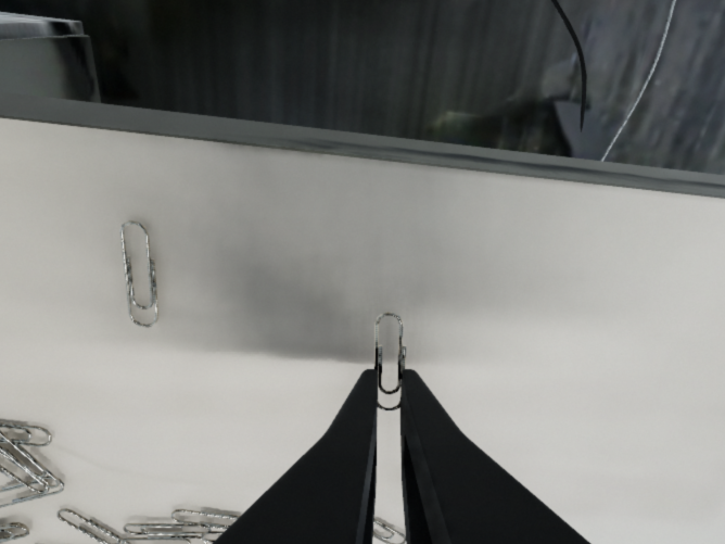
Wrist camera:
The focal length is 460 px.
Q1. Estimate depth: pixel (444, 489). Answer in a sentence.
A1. Looking through the camera, pixel (444, 489) is about 6.0cm away.

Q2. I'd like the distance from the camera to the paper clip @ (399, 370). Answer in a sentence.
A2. Along the camera's viewing axis, the paper clip @ (399, 370) is 10.7cm out.

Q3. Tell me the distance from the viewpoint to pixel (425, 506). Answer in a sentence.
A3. Judging by eye, pixel (425, 506) is 6.8cm from the camera.

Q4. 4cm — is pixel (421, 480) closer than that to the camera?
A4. No.

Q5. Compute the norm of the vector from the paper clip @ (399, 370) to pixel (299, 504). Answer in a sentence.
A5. The actual distance between the paper clip @ (399, 370) and pixel (299, 504) is close to 5.3cm.

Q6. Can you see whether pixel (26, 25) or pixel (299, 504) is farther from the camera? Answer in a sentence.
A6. Between pixel (26, 25) and pixel (299, 504), the greater distance from the camera belongs to pixel (26, 25).

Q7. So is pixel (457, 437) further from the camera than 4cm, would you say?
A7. Yes.

